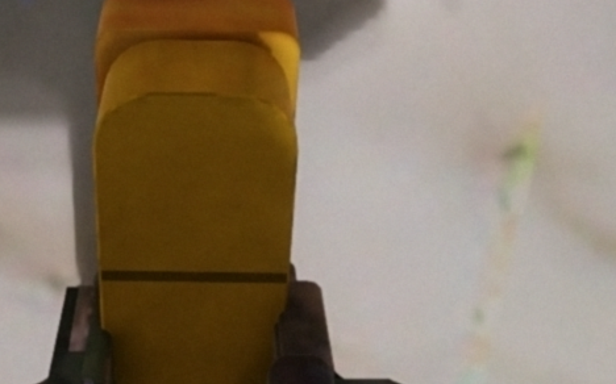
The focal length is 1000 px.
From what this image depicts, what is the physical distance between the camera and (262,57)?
15.2 centimetres

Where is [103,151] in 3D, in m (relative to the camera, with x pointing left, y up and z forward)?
(0.029, 0.006, 0.140)

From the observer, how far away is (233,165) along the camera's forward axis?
0.143m

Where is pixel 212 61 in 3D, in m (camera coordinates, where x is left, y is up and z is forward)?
(0.014, 0.019, 0.147)

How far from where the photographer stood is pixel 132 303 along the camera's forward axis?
153 millimetres

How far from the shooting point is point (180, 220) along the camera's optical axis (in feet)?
0.481

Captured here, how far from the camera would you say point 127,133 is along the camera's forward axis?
0.455 feet

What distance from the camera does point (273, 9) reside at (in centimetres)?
16.2

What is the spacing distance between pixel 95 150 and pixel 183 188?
0.014 m

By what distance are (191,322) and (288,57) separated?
0.145 feet

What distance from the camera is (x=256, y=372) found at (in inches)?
6.39

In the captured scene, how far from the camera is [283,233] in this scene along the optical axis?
0.490ft

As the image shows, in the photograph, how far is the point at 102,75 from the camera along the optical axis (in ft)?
0.508

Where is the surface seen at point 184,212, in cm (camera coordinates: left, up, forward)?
(1.8, -0.3, 14.6)
